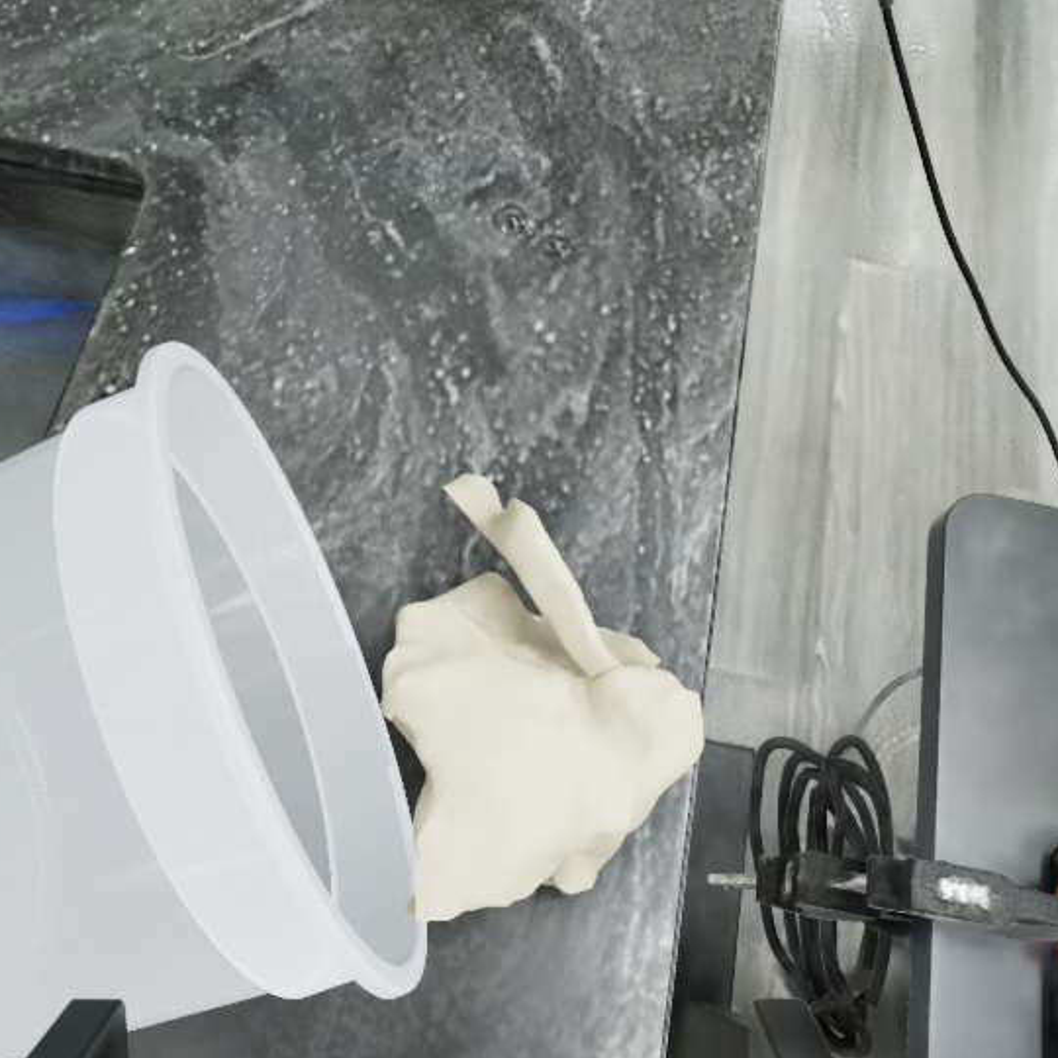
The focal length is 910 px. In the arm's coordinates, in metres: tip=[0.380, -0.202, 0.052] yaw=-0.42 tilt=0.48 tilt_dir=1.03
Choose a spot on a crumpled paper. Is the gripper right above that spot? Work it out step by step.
Crumpled paper: at (535, 731)
Going straight down, the gripper lands at: (443, 975)
Offset right in the image: about 0.018 m
Offset up in the image: about 0.046 m
Image right, in the arm's axes = (cos(yaw), sin(yaw)) = (cos(-0.42), sin(-0.42)) = (0.913, -0.408)
Image up, in the arm's axes = (-sin(yaw), cos(yaw)) = (0.408, 0.913)
Move = offset right * image right + offset up * image up = 0.018 * (0.913, -0.408) + 0.046 * (0.408, 0.913) = (0.035, 0.035) m
Goal = tip + move = (0.380, -0.202) + (0.035, 0.035) = (0.415, -0.167) m
Distance to move = sqrt(0.035^2 + 0.035^2) = 0.049 m
Lined up (within 0.02 m)? 0.049 >= 0.02, so no
